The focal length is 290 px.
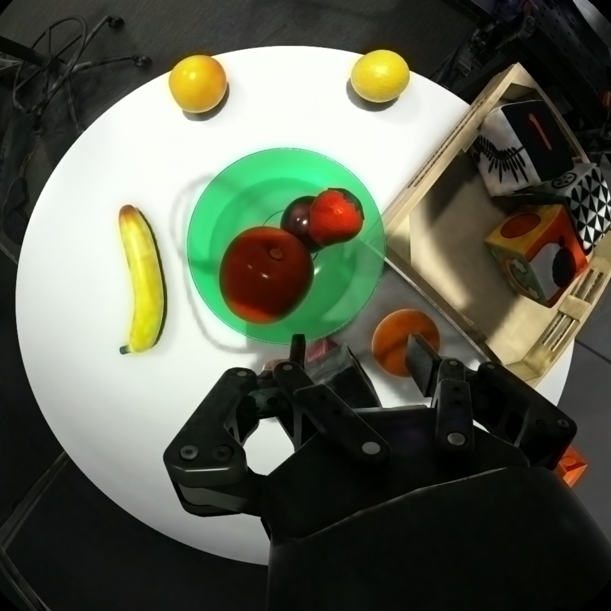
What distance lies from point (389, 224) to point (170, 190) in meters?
0.227

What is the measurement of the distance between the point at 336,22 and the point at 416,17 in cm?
35.9

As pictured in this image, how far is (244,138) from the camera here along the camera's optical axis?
254mm

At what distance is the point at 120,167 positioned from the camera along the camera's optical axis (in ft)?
0.848

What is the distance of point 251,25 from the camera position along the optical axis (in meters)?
0.731

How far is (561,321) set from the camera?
1.028 ft

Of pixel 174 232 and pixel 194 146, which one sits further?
pixel 174 232

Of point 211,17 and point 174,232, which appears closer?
point 174,232

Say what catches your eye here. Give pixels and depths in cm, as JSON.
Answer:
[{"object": "red apple", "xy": [261, 271], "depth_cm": 19.0}, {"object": "patterned cube", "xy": [531, 248], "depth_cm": 20.4}, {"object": "yellow fruit", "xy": [187, 89], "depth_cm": 19.2}, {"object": "small red fruit", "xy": [343, 225], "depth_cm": 19.8}, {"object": "yellow banana", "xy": [150, 318], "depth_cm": 28.0}, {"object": "lemon", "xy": [383, 84], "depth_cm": 19.6}]

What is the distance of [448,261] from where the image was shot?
11.25 inches

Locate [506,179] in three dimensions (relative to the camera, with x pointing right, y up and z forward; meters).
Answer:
(0.196, 0.121, 0.212)

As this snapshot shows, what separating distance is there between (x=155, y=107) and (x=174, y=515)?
2.353 ft

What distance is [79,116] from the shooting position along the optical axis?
81.8cm

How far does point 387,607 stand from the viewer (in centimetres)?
2.1

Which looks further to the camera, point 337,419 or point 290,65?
point 290,65

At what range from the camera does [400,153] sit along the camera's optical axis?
25.7 centimetres

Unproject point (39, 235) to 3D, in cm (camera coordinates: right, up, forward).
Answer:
(-38.4, 10.0, 27.9)

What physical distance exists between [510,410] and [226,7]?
146.6 centimetres
